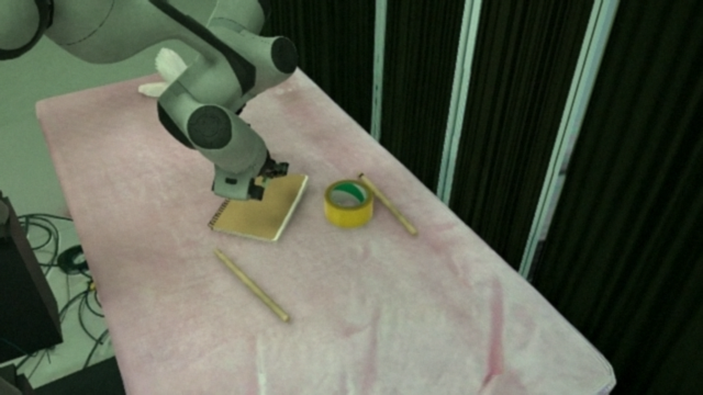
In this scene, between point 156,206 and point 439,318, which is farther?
point 156,206

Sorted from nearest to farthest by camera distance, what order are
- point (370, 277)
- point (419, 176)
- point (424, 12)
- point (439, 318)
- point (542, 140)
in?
1. point (439, 318)
2. point (370, 277)
3. point (542, 140)
4. point (424, 12)
5. point (419, 176)

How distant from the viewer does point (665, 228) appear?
1071 millimetres

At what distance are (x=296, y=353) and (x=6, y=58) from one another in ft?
2.006

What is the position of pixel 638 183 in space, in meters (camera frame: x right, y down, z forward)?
(0.522, -0.025, 1.074)

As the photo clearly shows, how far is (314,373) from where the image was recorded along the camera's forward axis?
961 mm

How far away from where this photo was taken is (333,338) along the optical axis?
1015 millimetres

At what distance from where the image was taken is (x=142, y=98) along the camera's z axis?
1627mm

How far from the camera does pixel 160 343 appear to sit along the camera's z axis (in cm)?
99.9

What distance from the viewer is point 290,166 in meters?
1.394

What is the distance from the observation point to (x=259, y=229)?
1.208 metres

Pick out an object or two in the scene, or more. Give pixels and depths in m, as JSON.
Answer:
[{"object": "wooden drumstick", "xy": [234, 268], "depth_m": 1.120}, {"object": "yellow tape roll", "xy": [342, 215], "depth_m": 1.211}]

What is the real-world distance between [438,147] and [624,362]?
842 mm

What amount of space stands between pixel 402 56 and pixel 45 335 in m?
1.294

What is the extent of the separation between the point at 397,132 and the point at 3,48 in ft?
5.191

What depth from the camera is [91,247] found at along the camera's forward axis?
117.8cm

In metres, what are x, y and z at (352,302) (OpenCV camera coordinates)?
(0.001, 0.191, 1.077)

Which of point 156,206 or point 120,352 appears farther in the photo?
point 156,206
